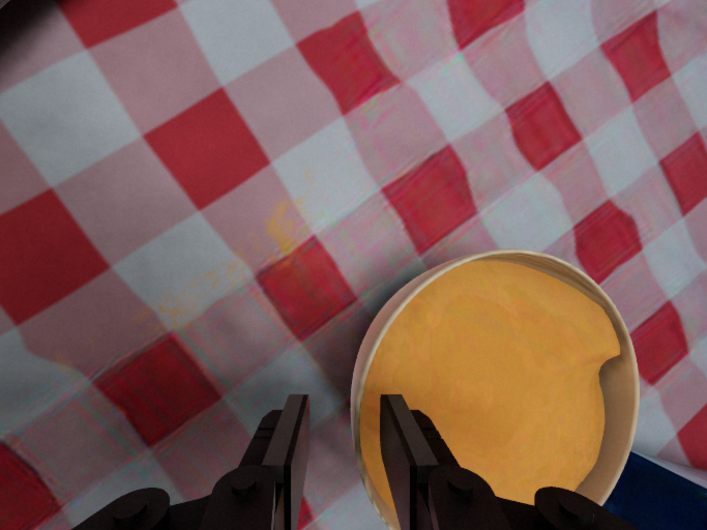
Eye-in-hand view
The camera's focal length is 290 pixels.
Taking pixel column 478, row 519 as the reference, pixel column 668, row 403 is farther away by 16.1 cm.
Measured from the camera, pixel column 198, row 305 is 13.7 cm away.
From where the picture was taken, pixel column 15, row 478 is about 11.9 cm away.
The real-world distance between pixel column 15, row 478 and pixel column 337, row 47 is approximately 25.4 cm.
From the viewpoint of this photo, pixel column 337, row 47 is 15.1 cm away.
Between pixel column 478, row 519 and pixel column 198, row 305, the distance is 13.2 cm.
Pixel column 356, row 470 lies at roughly 15.8 cm from the camera.
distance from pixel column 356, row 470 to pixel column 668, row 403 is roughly 22.1 cm
